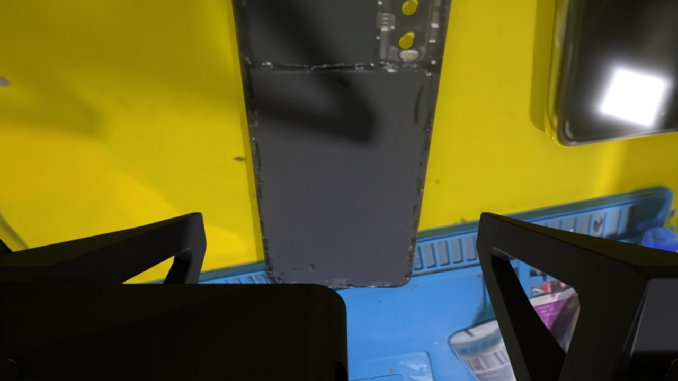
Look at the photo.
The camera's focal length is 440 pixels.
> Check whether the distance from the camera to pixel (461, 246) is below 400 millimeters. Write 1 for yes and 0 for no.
1
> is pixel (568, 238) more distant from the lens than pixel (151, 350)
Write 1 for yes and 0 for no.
1
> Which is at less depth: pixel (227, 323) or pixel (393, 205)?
Pixel (227, 323)
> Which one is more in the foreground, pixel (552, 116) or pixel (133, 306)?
Pixel (133, 306)
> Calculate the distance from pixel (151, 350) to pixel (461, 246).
175 millimeters
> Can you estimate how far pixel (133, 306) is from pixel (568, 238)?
92 millimeters
